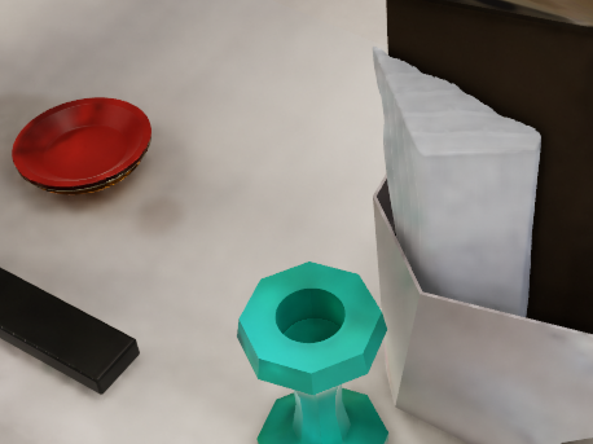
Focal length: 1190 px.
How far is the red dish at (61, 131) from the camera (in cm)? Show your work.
True size ≈ 17.5 cm
Opposite edges: (13, 159), (150, 125)
Apparent size = sqrt((150 - 13)^2 + (159 - 125)^2) = 141 px
Depth = focal length * true size / apparent size = 1190 * 17.5 / 141 = 147.7 cm
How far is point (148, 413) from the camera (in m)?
1.28
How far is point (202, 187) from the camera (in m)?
1.50
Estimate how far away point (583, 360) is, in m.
1.01
